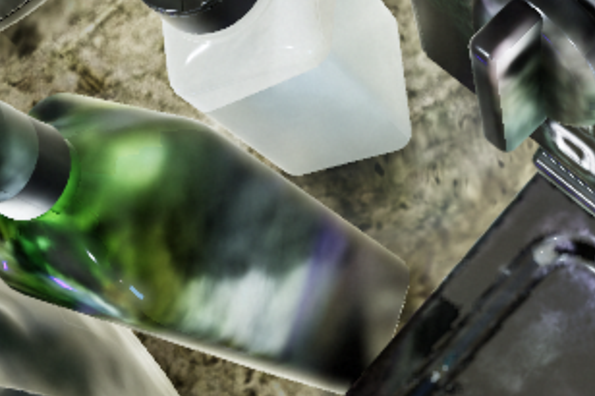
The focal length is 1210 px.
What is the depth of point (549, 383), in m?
0.524
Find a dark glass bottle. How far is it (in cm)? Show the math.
Position in the image: (122, 257)
Edge pixels: (168, 340), (232, 141)
Apparent span = √((232 − 168)² + (340 − 141)²) = 209 px
Physical span ≈ 7.3 cm
Depth = focal length × physical span / apparent span = 1210 × 7.3 / 209 = 42.3 cm
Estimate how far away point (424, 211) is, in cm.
60.8
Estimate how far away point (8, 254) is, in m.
0.404
